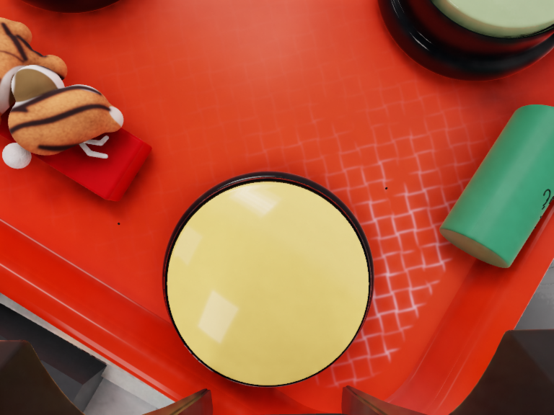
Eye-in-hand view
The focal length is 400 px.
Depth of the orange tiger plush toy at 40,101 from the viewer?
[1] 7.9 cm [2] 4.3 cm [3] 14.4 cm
[3]
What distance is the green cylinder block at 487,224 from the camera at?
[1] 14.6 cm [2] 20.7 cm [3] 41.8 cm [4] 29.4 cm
[1]
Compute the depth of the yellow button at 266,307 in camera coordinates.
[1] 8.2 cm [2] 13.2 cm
[2]
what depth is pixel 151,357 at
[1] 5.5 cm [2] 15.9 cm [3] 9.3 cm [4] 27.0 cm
[2]
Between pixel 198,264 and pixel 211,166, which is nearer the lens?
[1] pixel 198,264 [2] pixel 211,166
[1]
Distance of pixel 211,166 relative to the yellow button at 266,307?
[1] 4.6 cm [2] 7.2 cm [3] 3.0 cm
[2]
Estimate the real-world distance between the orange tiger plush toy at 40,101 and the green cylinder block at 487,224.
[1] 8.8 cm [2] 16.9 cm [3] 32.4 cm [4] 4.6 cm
[2]
